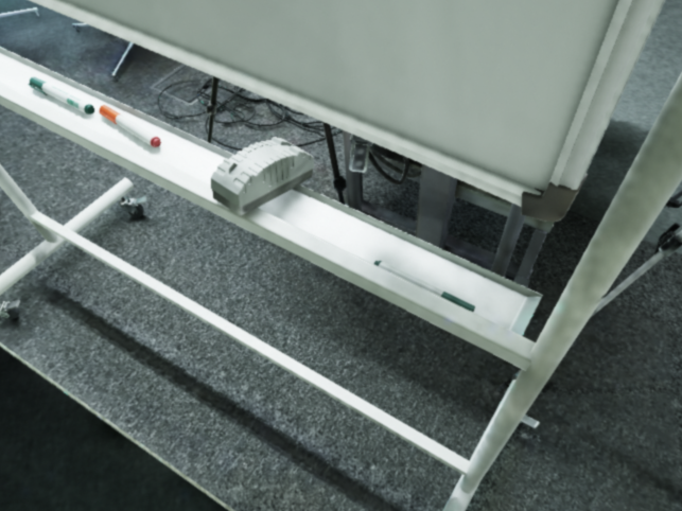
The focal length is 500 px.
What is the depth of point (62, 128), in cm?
75.9
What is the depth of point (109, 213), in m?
1.578
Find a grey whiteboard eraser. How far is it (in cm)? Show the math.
Location: (265, 163)
Edges: (213, 198), (302, 150)
Size in pixels = sqrt((302 - 213)^2 + (198 - 150)^2) = 101 px
Actual size: about 13.4 cm
Depth = focal length * actual size / size in pixels = 500 * 13.4 / 101 = 66.3 cm
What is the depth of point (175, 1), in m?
0.461
